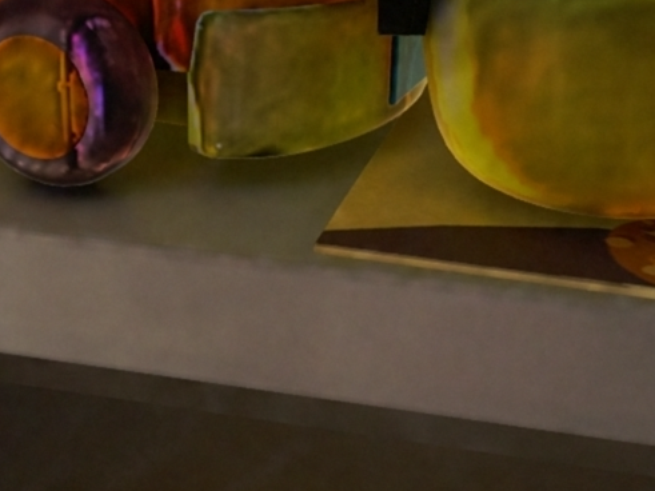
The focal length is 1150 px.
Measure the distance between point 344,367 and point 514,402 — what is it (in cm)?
2.2

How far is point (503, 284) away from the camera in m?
0.145

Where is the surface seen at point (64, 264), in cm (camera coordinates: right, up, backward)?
(-3.6, -0.3, -15.6)

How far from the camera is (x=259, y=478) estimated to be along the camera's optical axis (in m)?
0.586

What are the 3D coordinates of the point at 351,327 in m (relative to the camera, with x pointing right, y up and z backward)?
(0.003, -0.011, -0.151)

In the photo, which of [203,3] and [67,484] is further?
[67,484]

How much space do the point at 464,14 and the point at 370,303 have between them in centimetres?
3.9

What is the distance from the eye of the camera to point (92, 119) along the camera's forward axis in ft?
0.521

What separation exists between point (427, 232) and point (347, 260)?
1.2 cm

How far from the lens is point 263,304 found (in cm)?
15.2

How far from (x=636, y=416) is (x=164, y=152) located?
0.085 metres

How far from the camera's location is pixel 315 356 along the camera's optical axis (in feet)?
0.504

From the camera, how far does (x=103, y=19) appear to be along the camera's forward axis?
0.515 feet

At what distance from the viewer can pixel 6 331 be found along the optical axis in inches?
6.41

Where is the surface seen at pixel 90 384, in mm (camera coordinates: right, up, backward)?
(-133, -78, -651)

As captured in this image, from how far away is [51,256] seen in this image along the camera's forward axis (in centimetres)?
15.6

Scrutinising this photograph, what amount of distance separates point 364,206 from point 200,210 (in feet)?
0.077

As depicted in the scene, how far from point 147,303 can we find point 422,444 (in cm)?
47.7

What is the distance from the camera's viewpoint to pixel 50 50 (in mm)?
157
